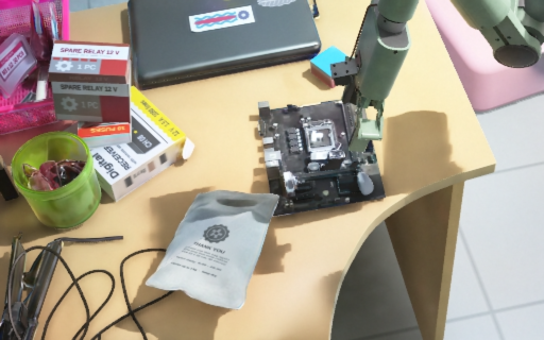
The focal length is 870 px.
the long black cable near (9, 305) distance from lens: 1.25 meters
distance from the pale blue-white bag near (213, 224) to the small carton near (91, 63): 0.33 meters
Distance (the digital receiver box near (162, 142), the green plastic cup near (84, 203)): 0.16 meters
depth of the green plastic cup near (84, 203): 1.37 meters
